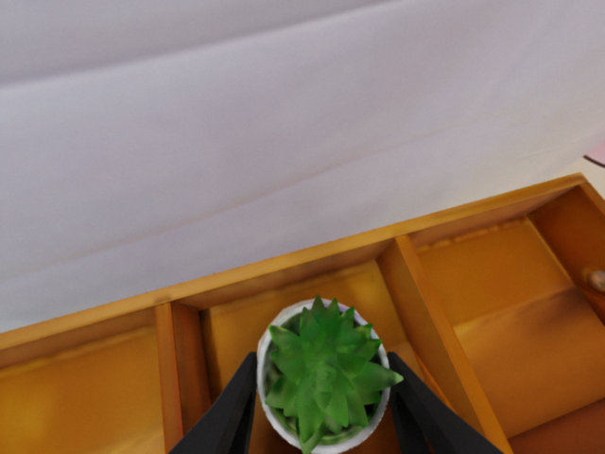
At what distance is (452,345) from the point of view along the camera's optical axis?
125 mm

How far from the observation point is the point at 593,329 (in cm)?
16.9

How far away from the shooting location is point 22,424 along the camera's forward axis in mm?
142

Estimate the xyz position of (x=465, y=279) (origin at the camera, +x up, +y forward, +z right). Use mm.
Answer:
(-36, 180, 111)

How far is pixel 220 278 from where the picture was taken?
13.5 centimetres

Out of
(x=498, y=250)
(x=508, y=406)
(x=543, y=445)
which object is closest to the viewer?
(x=543, y=445)

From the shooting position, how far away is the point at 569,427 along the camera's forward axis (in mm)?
138

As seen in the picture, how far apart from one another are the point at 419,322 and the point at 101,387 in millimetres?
182

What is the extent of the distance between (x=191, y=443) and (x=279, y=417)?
0.145ft

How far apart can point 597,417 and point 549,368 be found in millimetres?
26

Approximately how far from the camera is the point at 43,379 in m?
0.151

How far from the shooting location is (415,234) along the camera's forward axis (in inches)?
6.05

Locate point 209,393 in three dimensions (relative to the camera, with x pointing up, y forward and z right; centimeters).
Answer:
(-9.4, 14.9, -5.2)

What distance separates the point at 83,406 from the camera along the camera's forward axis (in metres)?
0.146

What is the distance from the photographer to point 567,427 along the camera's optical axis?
13.8cm

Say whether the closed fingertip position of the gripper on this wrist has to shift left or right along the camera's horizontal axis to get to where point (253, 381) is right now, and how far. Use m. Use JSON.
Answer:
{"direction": "left", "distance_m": 0.029}

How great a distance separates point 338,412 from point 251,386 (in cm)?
3.7

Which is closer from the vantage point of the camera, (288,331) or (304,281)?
(288,331)

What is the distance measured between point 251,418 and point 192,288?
64 mm

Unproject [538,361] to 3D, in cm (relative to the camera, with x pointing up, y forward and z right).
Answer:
(-8.2, 16.0, 14.3)

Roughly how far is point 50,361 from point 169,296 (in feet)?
0.315

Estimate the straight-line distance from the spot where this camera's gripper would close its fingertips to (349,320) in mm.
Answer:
29

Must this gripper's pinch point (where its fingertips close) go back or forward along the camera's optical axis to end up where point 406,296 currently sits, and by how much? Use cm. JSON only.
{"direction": "forward", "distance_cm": 3.0}

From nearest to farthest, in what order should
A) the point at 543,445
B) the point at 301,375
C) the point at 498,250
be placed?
the point at 301,375, the point at 543,445, the point at 498,250

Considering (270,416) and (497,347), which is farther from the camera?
(497,347)

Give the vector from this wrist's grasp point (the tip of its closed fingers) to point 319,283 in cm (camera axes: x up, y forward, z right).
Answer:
(2.4, 5.6, 0.2)

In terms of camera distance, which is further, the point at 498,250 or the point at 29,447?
the point at 498,250
